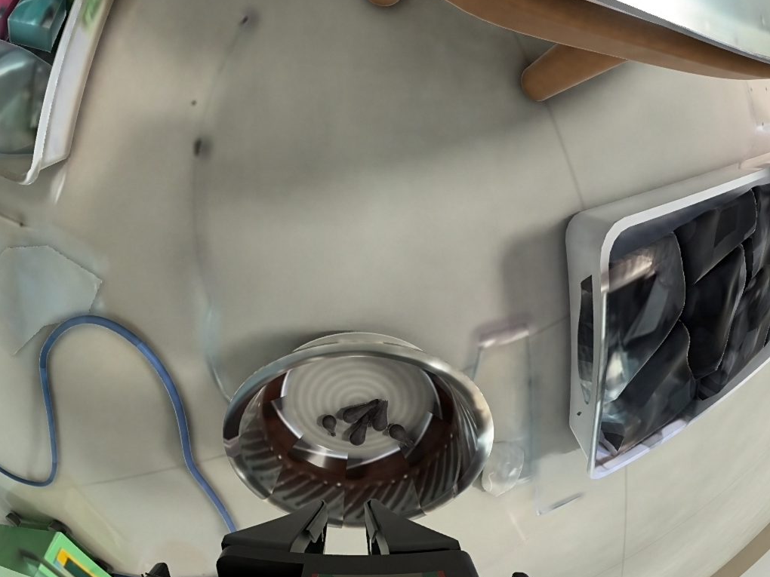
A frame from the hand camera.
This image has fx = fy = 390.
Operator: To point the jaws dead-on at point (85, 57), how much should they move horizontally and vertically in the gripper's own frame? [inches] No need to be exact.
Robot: 7 in left and 10 in up
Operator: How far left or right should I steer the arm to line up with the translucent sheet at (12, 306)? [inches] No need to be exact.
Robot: 13 in left
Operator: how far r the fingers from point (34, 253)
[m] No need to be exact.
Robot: 0.31 m
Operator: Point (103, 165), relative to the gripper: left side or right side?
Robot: left
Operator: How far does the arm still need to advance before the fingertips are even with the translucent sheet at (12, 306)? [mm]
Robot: 96 mm
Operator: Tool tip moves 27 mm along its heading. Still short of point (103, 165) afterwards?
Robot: yes
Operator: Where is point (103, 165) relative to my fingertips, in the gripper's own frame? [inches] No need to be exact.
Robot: 7 in left, 8 in up and 2 in forward
